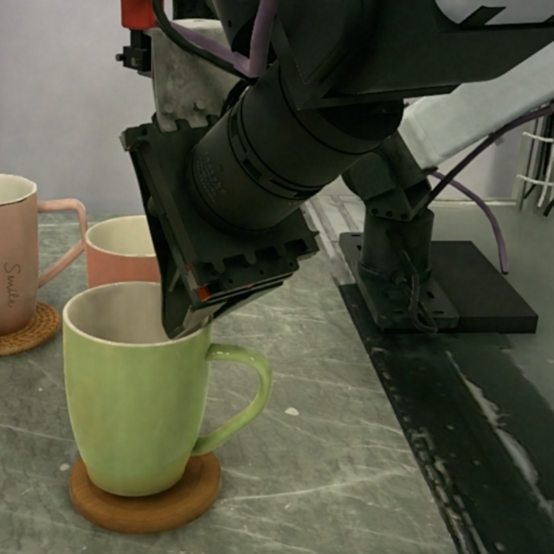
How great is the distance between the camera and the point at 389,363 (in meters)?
0.653

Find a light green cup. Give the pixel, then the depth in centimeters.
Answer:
(118, 421), 44.0 centimeters

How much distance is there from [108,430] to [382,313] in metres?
0.307

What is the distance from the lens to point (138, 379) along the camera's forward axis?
43.0 cm

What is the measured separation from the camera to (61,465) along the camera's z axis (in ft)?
1.705

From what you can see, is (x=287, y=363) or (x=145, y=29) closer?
(x=145, y=29)

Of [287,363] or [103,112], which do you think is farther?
[103,112]

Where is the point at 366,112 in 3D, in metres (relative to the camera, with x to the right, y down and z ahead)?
(0.037, -0.067, 0.338)

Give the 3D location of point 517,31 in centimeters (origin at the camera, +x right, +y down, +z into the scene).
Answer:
(7.9, -8.1, 27.4)

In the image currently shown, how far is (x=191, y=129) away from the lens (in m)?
0.429

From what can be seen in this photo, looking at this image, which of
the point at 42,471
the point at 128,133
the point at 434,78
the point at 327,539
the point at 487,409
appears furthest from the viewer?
the point at 487,409

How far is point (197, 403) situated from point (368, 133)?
0.194 metres

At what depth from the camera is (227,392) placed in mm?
608

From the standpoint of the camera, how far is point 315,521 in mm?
481

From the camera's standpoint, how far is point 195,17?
2.297ft

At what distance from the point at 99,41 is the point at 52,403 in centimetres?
51.0

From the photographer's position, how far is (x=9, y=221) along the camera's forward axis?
0.616 meters

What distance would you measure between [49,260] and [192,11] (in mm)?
286
